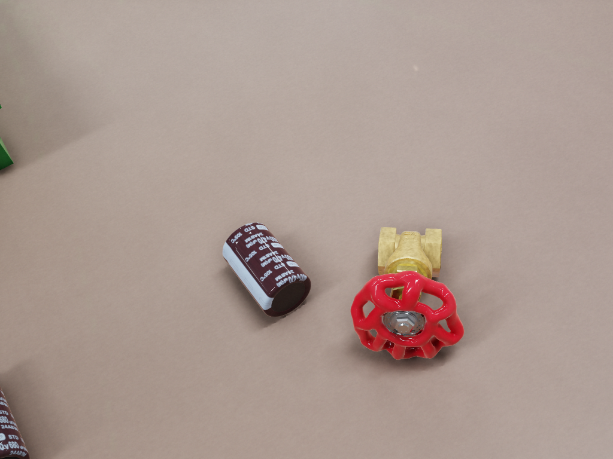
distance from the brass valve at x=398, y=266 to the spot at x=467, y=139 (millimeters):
126
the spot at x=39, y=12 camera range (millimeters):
599
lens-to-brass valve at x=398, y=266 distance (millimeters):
367
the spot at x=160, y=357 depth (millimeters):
389
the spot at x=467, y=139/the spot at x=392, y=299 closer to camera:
spot at x=392, y=299
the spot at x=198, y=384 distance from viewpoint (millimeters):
377
